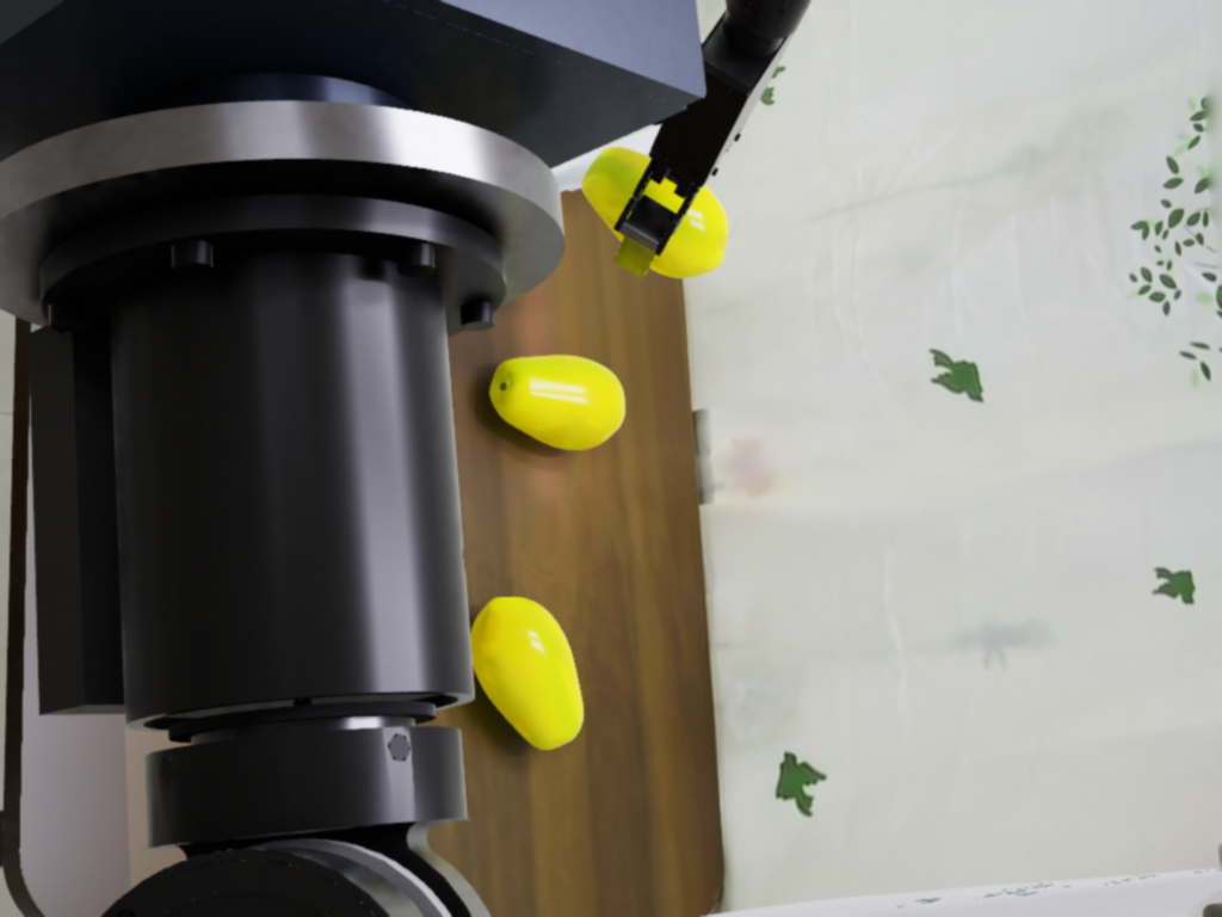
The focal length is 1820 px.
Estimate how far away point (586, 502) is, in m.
1.375
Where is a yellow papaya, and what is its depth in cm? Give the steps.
Location: (504, 658)
Opposite edges: (492, 599), (564, 743)
Apparent size = sqrt((564 - 492)^2 + (743 - 599)^2) = 161 px
Physical size: about 11.1 cm
Distance = focal length * physical size / apparent size = 1820 * 11.1 / 161 = 125.5 cm
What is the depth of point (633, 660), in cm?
137.6
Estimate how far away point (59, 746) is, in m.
1.006
